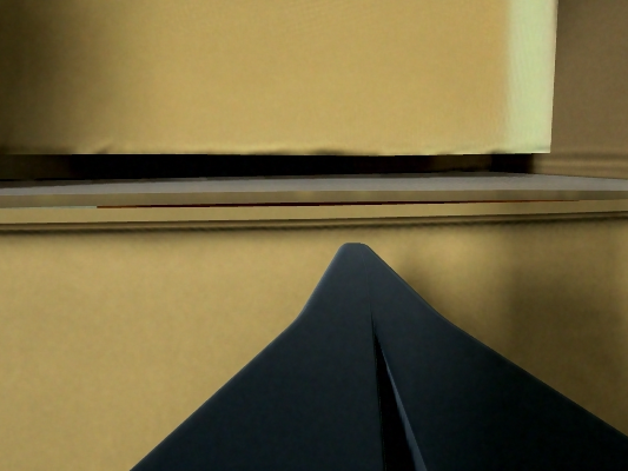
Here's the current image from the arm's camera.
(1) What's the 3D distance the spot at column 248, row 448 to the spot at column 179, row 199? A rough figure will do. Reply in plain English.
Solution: A straight line from the spot at column 248, row 448 to the spot at column 179, row 199 would be 0.11 m long.
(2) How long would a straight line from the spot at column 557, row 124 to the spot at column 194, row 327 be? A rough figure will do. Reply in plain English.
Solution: Between the spot at column 557, row 124 and the spot at column 194, row 327, the distance is 0.30 m.
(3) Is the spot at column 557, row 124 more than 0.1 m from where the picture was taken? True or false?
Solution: True.
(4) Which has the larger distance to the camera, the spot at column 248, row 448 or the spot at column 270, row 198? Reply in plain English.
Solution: Measured from the camera, the farther of the spot at column 248, row 448 and the spot at column 270, row 198 is the spot at column 270, row 198.
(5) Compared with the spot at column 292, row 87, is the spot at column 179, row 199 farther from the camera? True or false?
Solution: False.
